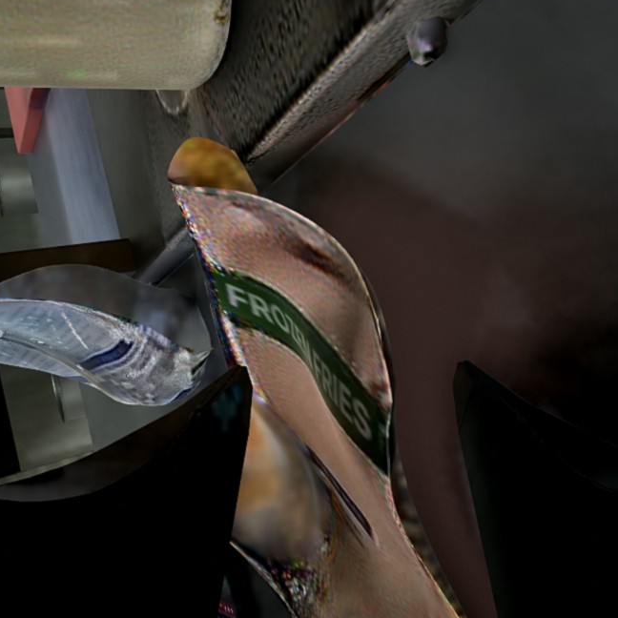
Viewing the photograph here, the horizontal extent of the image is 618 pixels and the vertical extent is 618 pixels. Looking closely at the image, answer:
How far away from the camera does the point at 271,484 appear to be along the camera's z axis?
260 mm

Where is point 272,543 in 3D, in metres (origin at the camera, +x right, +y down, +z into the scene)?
(-0.017, 0.112, 0.264)

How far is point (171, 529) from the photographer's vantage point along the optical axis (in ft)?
0.305

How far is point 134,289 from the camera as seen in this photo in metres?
0.324

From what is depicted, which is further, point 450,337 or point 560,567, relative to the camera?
point 450,337

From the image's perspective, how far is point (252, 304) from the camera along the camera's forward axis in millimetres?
210

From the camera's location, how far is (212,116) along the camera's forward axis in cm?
24.2

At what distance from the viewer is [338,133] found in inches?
7.69

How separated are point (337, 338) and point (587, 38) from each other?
88mm

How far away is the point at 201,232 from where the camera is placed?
0.208m

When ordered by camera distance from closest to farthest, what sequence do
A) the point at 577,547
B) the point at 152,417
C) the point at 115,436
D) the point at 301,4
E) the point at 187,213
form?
the point at 577,547
the point at 301,4
the point at 187,213
the point at 152,417
the point at 115,436

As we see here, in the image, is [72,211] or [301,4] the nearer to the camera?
[301,4]

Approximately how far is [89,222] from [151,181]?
0.309 m

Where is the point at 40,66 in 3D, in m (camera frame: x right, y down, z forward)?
(-0.091, -0.082, 0.189)

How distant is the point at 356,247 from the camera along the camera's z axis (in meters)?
0.199

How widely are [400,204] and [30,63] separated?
131 mm

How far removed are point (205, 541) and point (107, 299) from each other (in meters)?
0.220

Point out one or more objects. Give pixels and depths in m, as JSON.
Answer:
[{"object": "red cutting board", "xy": [24, 127], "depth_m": 0.774}]
